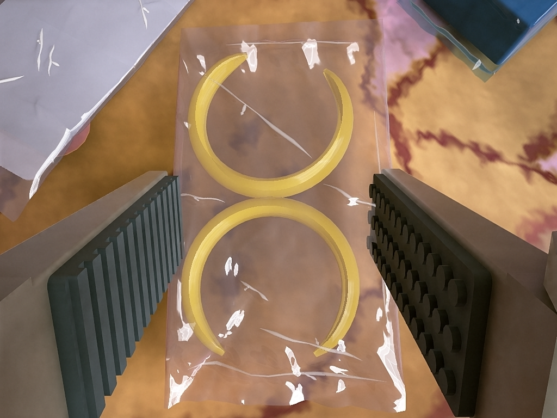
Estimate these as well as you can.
Question: Give me the range from the camera to the yellow hoop earrings located at (280, 311). Answer in m. No need to be exact.
Answer: 0.10 m.

Question: Give me the range from the camera to pixel (434, 167). Answer in m. No need to be exact.
Answer: 0.12 m.

Question: Give me the range from the camera to pixel (532, 203). Answer in m. No need to be exact.
Answer: 0.11 m.

Question: Give me the range from the camera to pixel (441, 101). Answer in m. No need to be exact.
Answer: 0.12 m.

